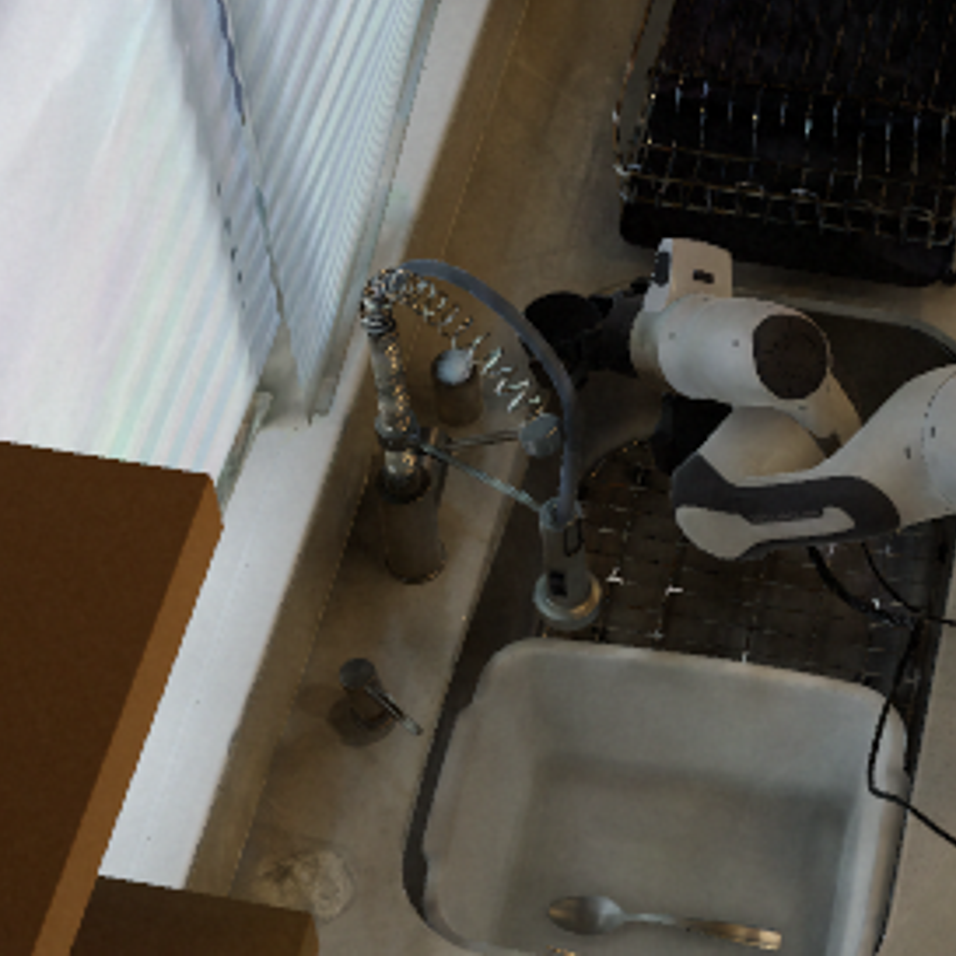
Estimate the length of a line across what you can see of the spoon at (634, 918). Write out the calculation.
True size ≈ 19.6 cm
Endpoints: (550, 912), (773, 929)
Size in pixels = sqrt((773 - 550)^2 + (929 - 912)^2) = 224 px
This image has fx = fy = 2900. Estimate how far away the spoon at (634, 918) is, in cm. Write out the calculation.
Distance = focal length * true size / size in pixels = 2900 * 19.6 / 224 = 253.8 cm
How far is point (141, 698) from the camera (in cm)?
101.5
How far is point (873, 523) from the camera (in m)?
2.207
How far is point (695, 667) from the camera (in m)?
2.490
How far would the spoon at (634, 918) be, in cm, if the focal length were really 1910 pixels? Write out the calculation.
Distance = focal length * true size / size in pixels = 1910 * 19.6 / 224 = 167.1 cm
